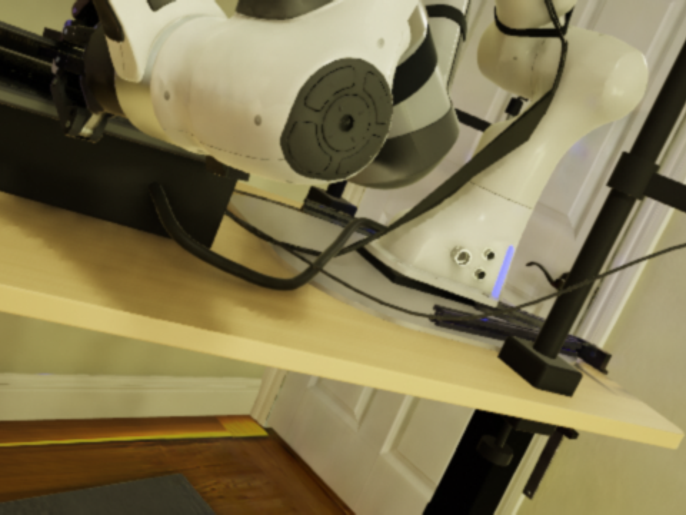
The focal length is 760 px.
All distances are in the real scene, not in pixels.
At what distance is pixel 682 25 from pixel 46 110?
4.884 ft

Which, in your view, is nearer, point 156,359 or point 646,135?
point 646,135

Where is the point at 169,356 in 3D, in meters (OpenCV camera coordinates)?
(-0.505, 0.289, 2.203)

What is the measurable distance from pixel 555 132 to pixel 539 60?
98 mm

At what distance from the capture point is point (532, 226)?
73.37 inches

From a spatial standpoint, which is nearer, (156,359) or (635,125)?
(635,125)

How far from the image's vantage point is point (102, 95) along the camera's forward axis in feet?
1.754

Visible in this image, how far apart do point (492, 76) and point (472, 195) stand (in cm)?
18.2

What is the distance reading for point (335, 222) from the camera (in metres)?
1.226

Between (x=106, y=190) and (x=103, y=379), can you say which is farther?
(x=103, y=379)

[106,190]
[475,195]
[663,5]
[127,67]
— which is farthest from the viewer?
[663,5]

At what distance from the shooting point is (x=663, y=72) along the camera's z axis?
5.520 ft

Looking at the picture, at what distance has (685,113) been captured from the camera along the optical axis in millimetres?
1638

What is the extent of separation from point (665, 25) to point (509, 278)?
2.237 feet

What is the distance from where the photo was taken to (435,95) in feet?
1.659

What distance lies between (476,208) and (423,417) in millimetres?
1102

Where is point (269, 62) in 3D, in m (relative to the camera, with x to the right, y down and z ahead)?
(-0.039, -0.104, 0.403)

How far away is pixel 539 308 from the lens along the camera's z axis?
182.7 cm

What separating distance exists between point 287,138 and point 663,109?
0.532m

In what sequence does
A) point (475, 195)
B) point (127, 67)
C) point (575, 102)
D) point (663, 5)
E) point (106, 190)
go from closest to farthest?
point (127, 67)
point (106, 190)
point (575, 102)
point (475, 195)
point (663, 5)

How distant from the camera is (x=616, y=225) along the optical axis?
80.5 cm

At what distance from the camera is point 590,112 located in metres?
0.973

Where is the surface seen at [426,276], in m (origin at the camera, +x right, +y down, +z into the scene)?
(0.110, 0.025, 0.996)
